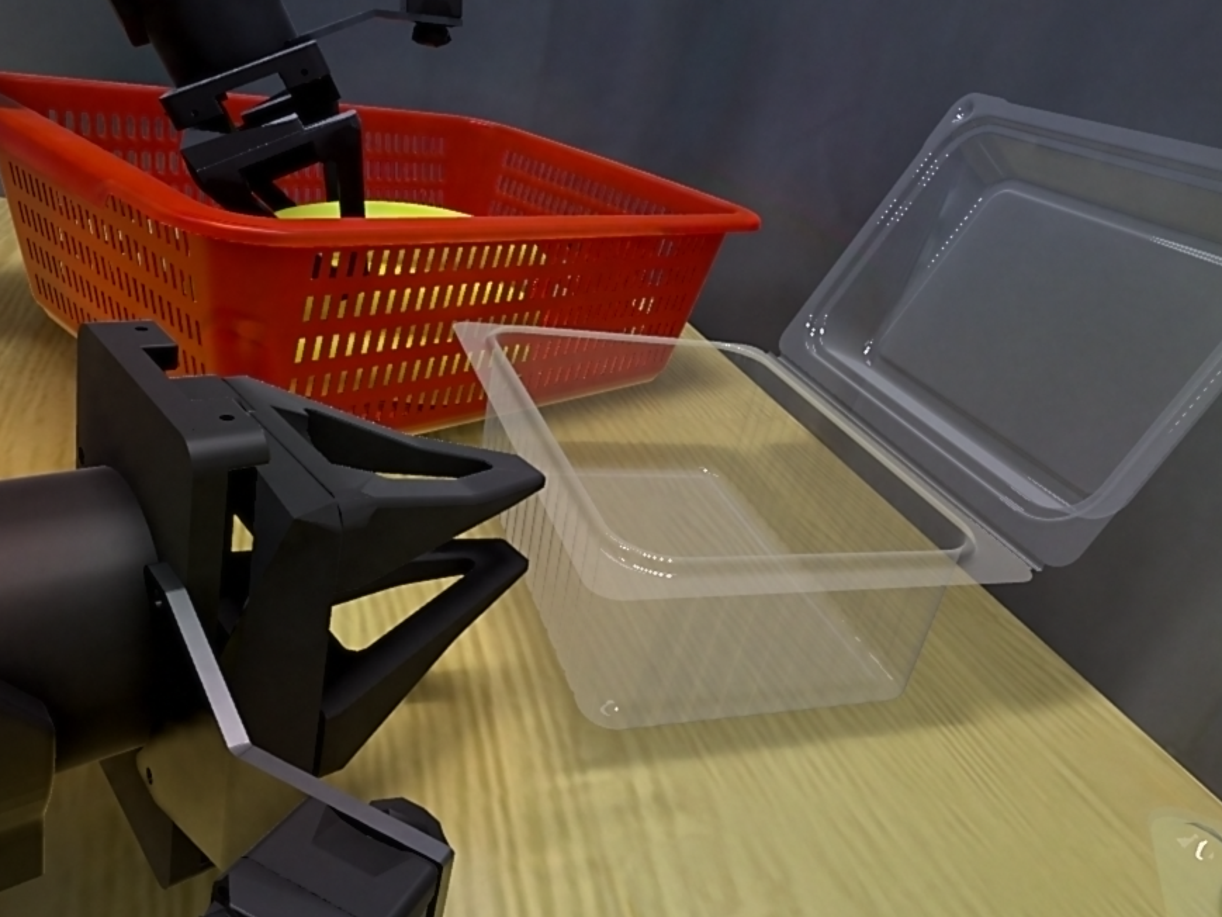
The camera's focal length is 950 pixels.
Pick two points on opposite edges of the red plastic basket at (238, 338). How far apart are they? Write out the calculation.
Actual size: about 34.8 cm
Opposite edges: (15, 233), (695, 301)
Apparent size = sqrt((695 - 15)^2 + (301 - 233)^2) = 683 px
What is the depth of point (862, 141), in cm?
56.4
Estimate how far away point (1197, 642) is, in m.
0.359
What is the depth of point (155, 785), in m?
0.178
